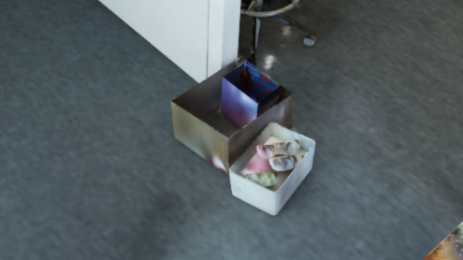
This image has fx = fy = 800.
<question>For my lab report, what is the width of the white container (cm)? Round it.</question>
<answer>42 centimetres</answer>
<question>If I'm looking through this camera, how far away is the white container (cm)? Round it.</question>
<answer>359 centimetres</answer>
